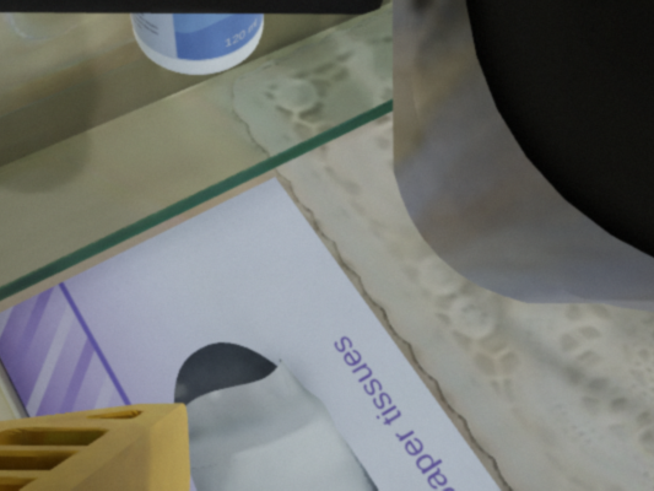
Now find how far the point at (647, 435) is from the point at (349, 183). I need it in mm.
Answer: 158
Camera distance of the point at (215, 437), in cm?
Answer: 27.9
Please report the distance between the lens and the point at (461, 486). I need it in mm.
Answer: 276
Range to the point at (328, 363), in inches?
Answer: 11.6
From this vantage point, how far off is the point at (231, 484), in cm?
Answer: 27.6
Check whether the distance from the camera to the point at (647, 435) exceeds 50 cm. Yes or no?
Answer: no
